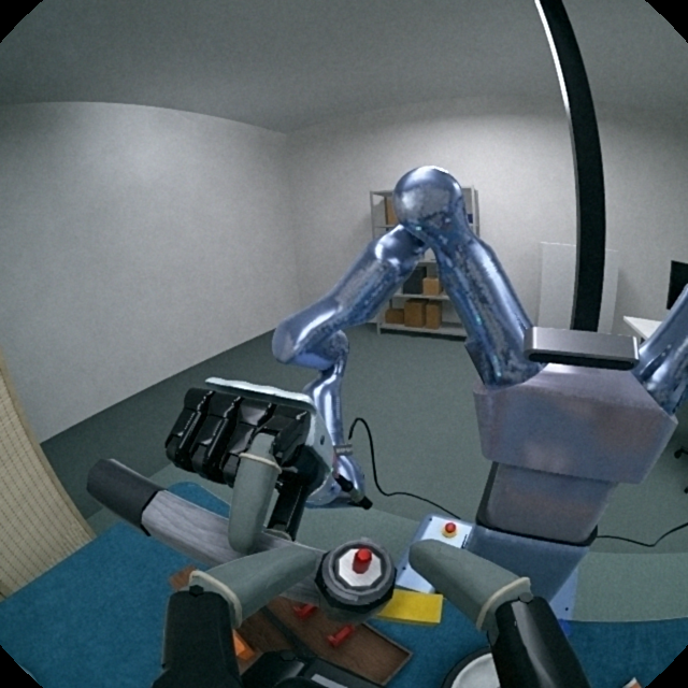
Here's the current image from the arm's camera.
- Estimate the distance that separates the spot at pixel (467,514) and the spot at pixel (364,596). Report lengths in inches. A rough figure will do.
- about 61in
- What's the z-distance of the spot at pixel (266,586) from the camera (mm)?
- about 71mm
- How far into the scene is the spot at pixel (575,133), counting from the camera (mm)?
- about 276mm
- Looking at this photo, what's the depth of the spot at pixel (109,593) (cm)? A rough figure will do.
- about 29cm
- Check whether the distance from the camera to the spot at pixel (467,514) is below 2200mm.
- yes
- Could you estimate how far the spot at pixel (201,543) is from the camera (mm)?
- about 112mm
